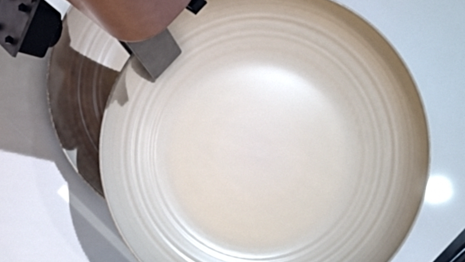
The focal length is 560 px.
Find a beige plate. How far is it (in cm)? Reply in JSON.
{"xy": [311, 168], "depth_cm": 35.0}
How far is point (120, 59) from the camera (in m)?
0.40
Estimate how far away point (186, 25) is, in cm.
33.1
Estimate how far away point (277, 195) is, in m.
0.35
